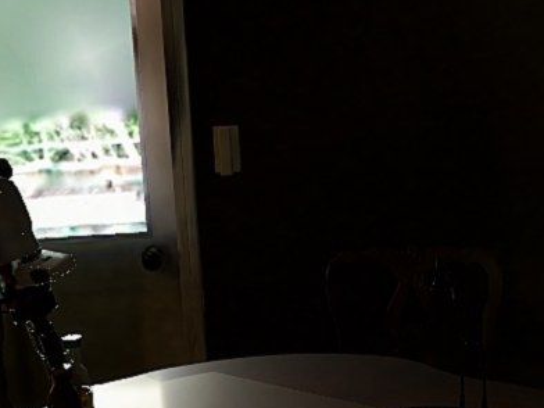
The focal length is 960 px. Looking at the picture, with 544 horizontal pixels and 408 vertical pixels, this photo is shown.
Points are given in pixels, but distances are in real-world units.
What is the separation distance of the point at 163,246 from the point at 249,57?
0.593 m

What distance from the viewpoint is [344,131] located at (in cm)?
274.4

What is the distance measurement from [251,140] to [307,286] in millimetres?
455

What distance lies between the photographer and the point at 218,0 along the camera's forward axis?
2686 millimetres

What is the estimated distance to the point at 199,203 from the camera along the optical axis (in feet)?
9.046

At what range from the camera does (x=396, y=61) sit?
2723 millimetres

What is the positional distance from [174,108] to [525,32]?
1016mm

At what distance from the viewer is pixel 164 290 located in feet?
9.123

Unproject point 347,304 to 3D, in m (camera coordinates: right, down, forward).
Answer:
(0.222, 0.295, 2.809)

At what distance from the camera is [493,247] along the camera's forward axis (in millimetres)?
2801

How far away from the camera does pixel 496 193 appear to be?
109.46 inches

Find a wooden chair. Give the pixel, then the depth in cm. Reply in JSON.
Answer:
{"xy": [407, 260], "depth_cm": 264.6}

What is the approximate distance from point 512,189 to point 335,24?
0.700 m

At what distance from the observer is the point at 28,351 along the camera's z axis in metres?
2.792

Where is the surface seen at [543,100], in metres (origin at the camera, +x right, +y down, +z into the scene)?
(0.776, -0.295, 2.750)
